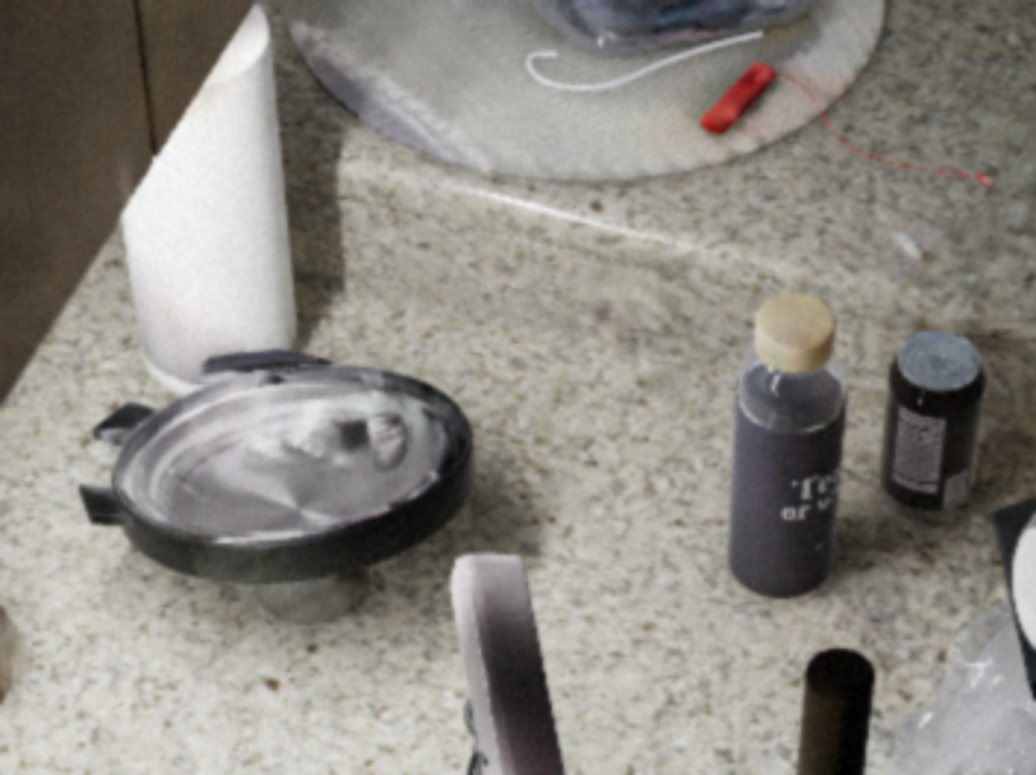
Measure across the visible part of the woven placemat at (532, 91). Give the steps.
Actual span ≈ 36.9 cm
Edge pixels: (326, 91), (850, 91)
Span in the image = 850 − 326 = 524 px
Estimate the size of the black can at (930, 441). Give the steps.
Actual span ≈ 12.5 cm
Edge pixels: (924, 510), (941, 332)
Span in the image = √((941 − 924)² + (510 − 332)²) = 179 px
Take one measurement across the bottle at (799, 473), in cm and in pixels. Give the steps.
Actual span ≈ 7.0 cm
Edge pixels: (731, 468), (838, 476)
Span in the image = √((838 − 731)² + (476 − 468)²) = 107 px
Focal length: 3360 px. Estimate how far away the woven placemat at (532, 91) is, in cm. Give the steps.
Distance from the camera = focal length × actual span / span in the image = 3360 × 36.9 / 524 = 236.6 cm
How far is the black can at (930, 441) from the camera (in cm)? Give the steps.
Distance from the camera = focal length × actual span / span in the image = 3360 × 12.5 / 179 = 234.6 cm
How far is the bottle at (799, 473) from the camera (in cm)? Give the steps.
Distance from the camera = focal length × actual span / span in the image = 3360 × 7.0 / 107 = 219.8 cm
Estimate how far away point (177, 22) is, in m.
1.586
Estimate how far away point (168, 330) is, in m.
2.268
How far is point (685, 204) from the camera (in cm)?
231.2
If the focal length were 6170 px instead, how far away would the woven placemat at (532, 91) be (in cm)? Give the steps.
Distance from the camera = focal length × actual span / span in the image = 6170 × 36.9 / 524 = 434.5 cm
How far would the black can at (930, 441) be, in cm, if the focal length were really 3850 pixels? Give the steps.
Distance from the camera = focal length × actual span / span in the image = 3850 × 12.5 / 179 = 268.9 cm
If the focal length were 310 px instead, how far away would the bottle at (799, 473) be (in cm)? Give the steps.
Distance from the camera = focal length × actual span / span in the image = 310 × 7.0 / 107 = 20.3 cm
